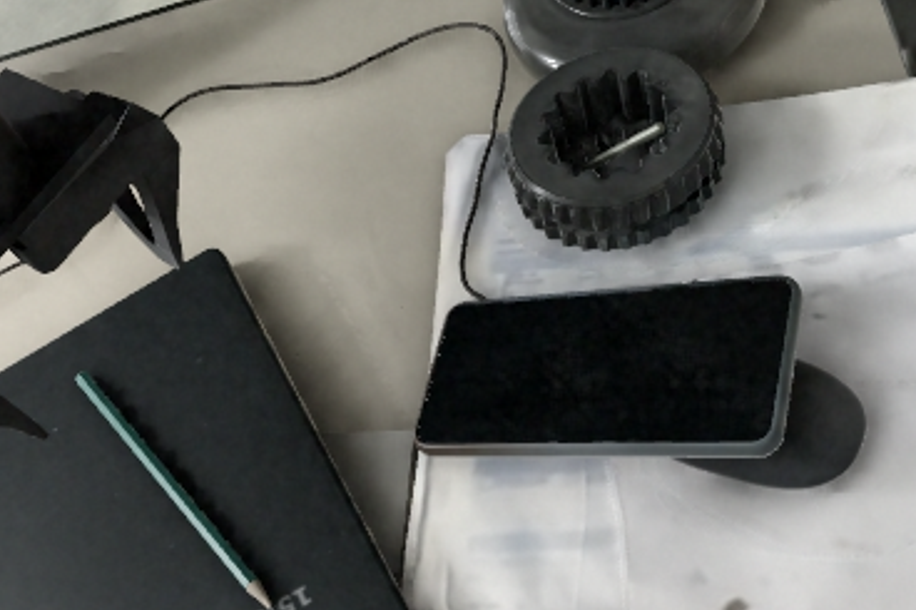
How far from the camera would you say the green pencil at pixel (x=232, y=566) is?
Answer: The scene depth at the green pencil at pixel (x=232, y=566) is 53.6 cm.
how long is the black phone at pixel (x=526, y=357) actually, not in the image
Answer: Lengthwise, the black phone at pixel (x=526, y=357) comes in at around 16.0 cm.
